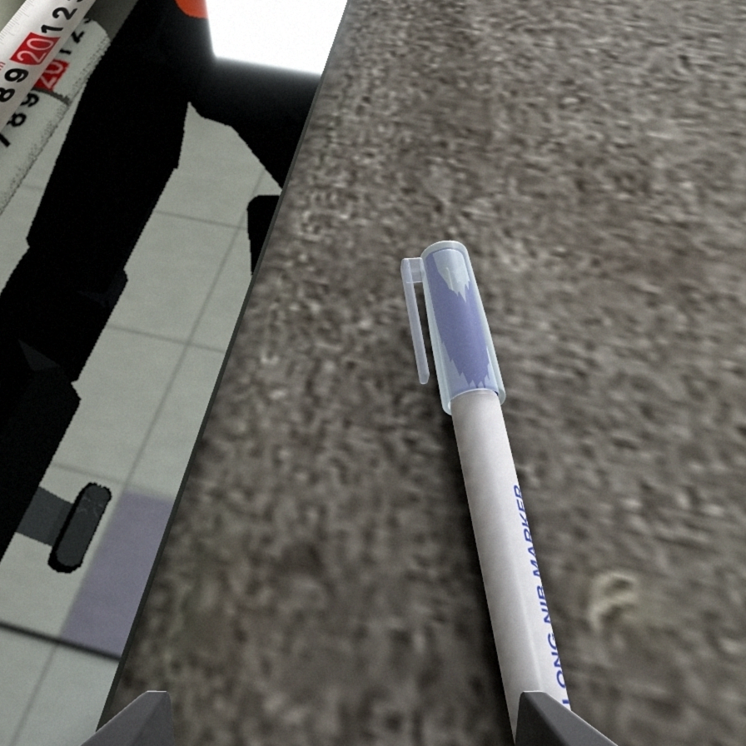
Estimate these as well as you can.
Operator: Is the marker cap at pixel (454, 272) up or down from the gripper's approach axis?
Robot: up
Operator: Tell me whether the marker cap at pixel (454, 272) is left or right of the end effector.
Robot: right
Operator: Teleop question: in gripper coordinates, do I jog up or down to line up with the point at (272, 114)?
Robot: up
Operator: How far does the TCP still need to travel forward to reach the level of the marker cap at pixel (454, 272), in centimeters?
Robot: ~9.1 cm
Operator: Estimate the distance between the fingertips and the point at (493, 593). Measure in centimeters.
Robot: ~5.1 cm
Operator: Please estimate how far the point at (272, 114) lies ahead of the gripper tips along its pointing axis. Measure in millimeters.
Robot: ~145 mm
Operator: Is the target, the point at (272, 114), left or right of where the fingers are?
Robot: left
